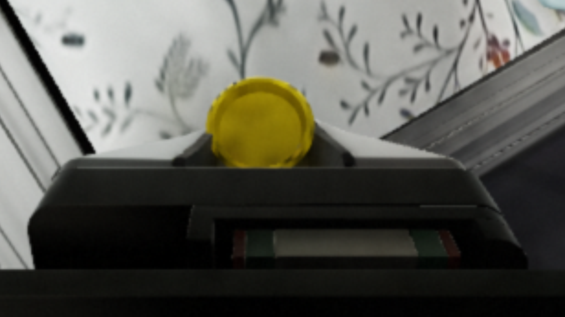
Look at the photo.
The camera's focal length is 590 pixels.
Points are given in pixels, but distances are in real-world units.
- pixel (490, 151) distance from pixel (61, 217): 0.336 m
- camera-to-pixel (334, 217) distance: 0.085 m
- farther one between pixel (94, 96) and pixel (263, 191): pixel (94, 96)
